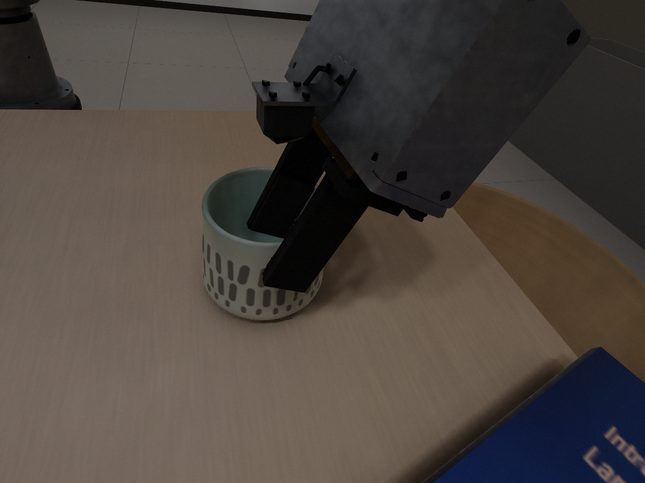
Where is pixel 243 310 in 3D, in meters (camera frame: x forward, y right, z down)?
(0.281, -0.060, 0.053)

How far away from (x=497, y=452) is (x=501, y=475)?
0.012 meters

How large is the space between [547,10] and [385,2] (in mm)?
71

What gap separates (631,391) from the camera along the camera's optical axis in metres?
0.246

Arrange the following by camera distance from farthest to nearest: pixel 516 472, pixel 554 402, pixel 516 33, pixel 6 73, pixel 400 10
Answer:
pixel 6 73 → pixel 554 402 → pixel 516 472 → pixel 400 10 → pixel 516 33

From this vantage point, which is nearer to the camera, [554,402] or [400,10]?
[400,10]

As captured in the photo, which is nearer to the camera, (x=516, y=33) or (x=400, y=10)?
(x=516, y=33)

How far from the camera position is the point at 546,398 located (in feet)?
0.771

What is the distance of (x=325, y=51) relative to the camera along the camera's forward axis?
20.0 centimetres

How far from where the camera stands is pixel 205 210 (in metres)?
0.257

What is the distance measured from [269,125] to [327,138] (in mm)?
30

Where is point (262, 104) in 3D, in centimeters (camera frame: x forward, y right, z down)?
(16.7, -2.7, -6.2)

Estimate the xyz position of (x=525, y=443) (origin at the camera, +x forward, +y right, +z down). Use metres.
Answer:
(0.213, 0.116, 0.116)

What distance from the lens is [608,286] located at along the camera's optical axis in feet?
1.459

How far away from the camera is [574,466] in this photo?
207 millimetres

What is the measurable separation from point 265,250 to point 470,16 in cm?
16.8

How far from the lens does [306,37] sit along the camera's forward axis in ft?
0.743

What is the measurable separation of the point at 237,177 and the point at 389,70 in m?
0.178

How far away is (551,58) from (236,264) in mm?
202

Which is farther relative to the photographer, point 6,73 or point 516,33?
point 6,73

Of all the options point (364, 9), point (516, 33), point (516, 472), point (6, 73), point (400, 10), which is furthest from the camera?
point (6, 73)

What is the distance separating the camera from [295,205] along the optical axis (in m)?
0.252

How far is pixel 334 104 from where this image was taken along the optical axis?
177 mm
